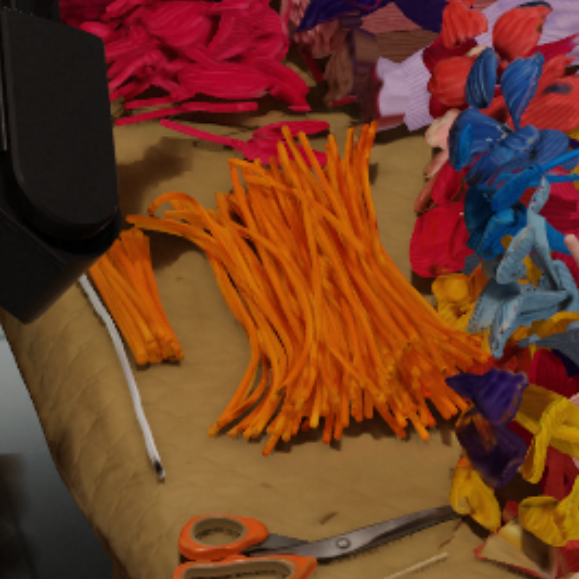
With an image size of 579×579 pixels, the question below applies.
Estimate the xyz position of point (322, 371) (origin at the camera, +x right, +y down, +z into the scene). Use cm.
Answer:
(2.4, 6.0, 253.3)

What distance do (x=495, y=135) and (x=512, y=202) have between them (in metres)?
0.106

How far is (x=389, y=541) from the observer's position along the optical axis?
2443 mm

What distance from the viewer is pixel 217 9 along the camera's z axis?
283.1 centimetres

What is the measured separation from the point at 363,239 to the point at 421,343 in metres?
0.123

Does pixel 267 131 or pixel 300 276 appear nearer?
pixel 300 276

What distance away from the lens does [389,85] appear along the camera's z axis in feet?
9.151

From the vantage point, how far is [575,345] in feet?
8.112

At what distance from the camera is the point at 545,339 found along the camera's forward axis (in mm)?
2470

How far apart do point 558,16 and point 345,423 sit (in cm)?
46.7

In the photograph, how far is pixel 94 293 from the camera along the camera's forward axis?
2650 mm

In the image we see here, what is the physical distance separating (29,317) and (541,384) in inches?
16.14

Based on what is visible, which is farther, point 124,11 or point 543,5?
point 124,11

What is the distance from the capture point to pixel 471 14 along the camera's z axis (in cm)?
262.2

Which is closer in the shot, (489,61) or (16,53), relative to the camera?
(16,53)

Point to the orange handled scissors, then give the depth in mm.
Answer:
(285, 551), 2428 mm

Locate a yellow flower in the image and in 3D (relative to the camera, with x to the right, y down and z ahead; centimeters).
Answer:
[554,528], at (18.2, 16.4, 237.6)

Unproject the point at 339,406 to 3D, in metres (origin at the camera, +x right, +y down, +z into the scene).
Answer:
(0.036, 0.085, 2.526)

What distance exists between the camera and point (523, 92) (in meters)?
2.564
